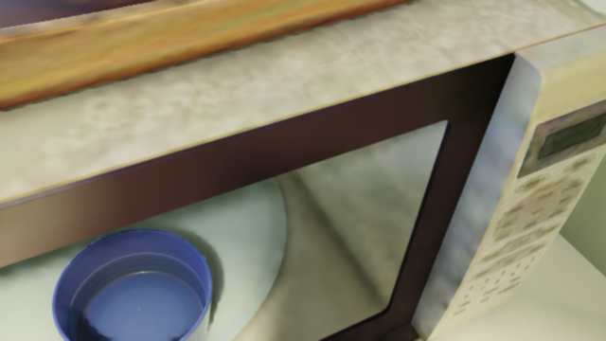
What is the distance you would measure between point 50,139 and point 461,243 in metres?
0.278

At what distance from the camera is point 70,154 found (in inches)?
9.59

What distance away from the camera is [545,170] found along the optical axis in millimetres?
368

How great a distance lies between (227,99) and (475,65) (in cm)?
13.0

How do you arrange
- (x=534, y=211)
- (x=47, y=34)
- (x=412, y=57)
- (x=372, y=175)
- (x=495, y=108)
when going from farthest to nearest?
(x=372, y=175) > (x=534, y=211) > (x=495, y=108) > (x=412, y=57) > (x=47, y=34)

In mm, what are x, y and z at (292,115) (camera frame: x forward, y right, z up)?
(270, -5, 25)

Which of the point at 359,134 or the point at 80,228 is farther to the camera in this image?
the point at 359,134

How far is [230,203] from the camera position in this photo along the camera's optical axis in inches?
21.24

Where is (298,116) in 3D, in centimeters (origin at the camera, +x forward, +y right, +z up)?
(27.2, -0.2, 2.5)

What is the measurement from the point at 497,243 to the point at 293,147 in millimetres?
198

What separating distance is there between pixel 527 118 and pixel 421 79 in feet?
0.227

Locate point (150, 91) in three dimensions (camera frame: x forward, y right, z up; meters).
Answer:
(0.274, -0.070, 0.036)

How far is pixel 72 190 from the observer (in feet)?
0.770

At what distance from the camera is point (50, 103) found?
0.264 m

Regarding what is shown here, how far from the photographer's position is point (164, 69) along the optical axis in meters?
0.286

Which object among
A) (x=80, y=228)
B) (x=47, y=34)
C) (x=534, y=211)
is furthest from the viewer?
(x=534, y=211)

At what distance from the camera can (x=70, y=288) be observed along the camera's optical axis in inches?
16.84

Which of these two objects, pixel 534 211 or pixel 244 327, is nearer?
pixel 534 211

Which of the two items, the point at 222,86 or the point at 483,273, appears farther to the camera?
the point at 483,273

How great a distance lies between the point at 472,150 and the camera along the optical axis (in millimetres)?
364

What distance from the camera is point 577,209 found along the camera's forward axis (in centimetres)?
59.6

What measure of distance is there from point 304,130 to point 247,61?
0.160 feet

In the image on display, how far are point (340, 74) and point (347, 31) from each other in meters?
0.038
